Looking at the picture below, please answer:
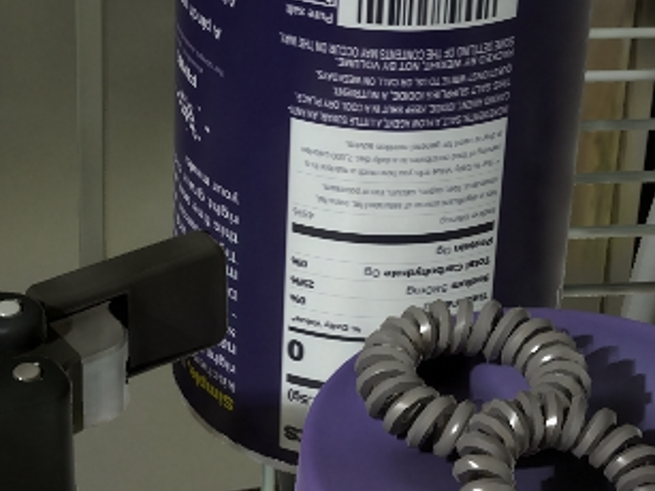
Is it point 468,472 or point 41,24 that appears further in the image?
point 41,24

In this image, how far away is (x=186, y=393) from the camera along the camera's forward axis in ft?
1.855

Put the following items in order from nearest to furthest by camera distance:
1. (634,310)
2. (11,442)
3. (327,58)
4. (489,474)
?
1. (489,474)
2. (11,442)
3. (327,58)
4. (634,310)

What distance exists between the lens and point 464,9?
0.490 m

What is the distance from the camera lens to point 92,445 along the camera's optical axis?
2.135 metres

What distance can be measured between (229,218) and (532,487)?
134mm

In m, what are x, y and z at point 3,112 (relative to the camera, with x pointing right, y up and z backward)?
(-0.239, 0.098, -1.941)

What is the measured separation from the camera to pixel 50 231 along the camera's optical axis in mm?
2011

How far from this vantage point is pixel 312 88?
50.0 centimetres

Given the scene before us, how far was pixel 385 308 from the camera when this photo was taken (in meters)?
0.524

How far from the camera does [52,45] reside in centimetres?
192.4

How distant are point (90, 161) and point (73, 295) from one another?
1.542m

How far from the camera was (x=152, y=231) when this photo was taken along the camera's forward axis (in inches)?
80.27

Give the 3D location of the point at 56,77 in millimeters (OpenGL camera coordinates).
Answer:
(-200, 123, -1939)

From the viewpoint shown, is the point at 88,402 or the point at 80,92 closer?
the point at 88,402

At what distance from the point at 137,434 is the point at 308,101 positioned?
165.8 centimetres

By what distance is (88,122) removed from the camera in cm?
196.3

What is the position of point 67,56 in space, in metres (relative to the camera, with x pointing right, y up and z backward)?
(-0.191, 0.139, -1.932)

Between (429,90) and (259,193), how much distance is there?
43 millimetres

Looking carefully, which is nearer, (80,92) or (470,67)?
(470,67)

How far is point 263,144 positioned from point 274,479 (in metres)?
0.091

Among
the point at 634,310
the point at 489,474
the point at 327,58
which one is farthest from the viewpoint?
the point at 634,310
